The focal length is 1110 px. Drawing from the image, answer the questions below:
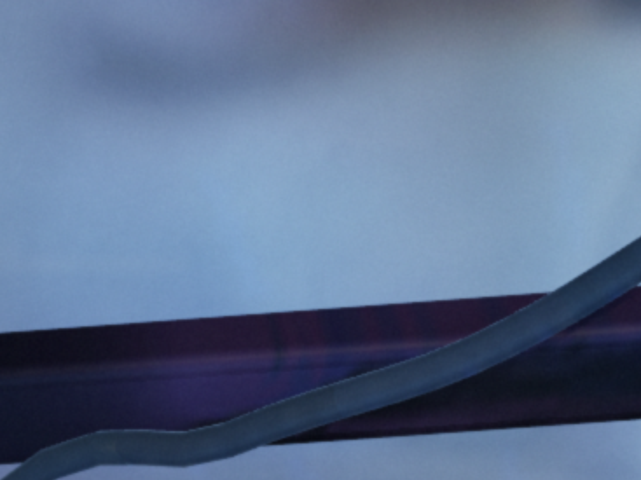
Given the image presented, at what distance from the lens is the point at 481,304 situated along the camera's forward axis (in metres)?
0.206

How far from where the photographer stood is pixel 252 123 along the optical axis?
517 mm

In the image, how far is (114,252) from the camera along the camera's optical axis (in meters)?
0.572

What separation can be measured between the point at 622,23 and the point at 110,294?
11.59 inches

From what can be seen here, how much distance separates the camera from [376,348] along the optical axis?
20.0 centimetres

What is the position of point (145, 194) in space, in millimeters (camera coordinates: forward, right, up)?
(548, -86, 22)

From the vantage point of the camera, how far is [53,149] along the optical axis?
53.5 centimetres

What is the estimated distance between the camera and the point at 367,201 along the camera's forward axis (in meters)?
0.539

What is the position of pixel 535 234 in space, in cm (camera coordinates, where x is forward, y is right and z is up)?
(54.2, 10.6, 0.3)

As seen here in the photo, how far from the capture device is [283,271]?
1.872ft

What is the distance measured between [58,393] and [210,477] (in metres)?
0.486

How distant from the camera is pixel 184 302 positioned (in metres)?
0.590

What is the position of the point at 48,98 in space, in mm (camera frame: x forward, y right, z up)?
(518, -126, 66)

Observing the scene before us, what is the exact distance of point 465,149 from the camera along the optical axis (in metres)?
0.515
